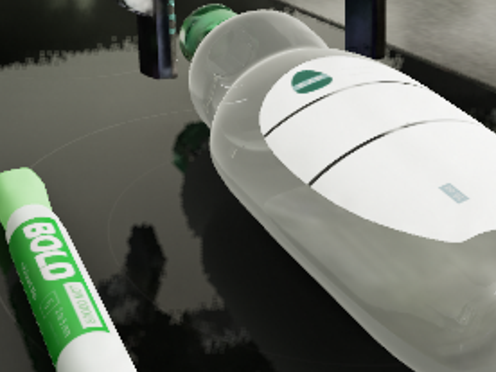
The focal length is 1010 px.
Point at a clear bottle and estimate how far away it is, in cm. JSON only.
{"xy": [302, 128], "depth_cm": 33.1}
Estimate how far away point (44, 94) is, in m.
0.445
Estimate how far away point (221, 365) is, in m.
0.284
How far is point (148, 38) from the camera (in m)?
0.377
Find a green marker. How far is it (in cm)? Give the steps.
Location: (69, 302)
Endpoints: (41, 334), (102, 303)
Apparent span = sqrt((102 - 41)^2 + (334 - 303)^2) = 68 px
Actual span ≈ 1.8 cm
Depth = focal length * actual span / apparent span = 1010 * 1.8 / 68 = 26.7 cm
